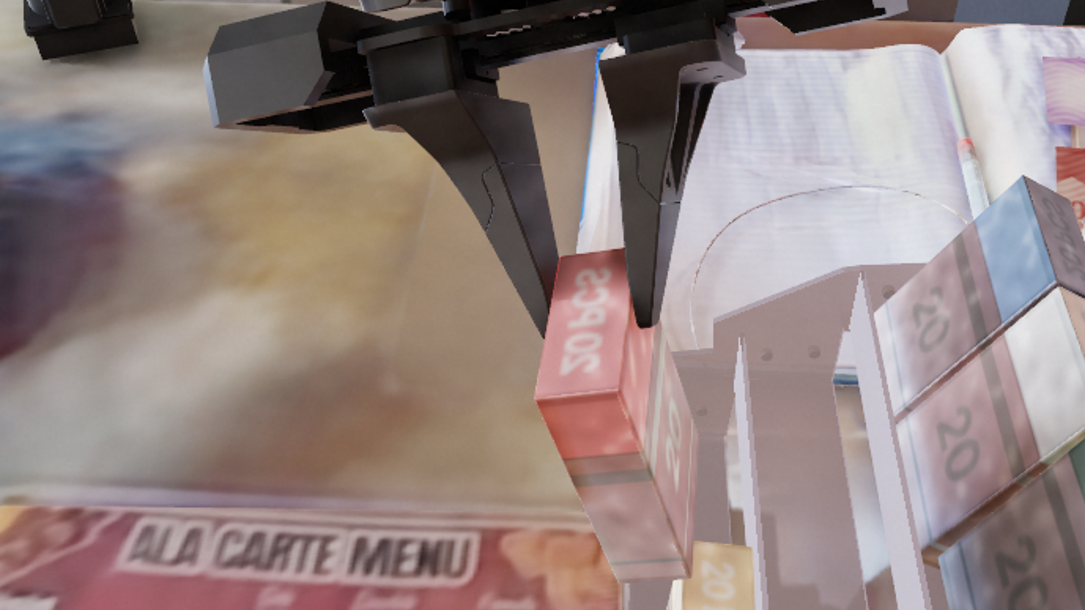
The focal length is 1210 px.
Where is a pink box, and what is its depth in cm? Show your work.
Location: (649, 470)
Edge pixels: (563, 255), (669, 579)
Size in pixels = √((669 − 563)² + (579 − 255)²) = 341 px
Physical size ≈ 10.0 cm
Distance from the camera = focal length × physical size ÷ size in pixels = 1210 × 10.0 ÷ 341 = 35.5 cm
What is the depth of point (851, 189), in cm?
65.3
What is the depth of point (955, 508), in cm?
38.8
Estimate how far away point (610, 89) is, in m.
0.30
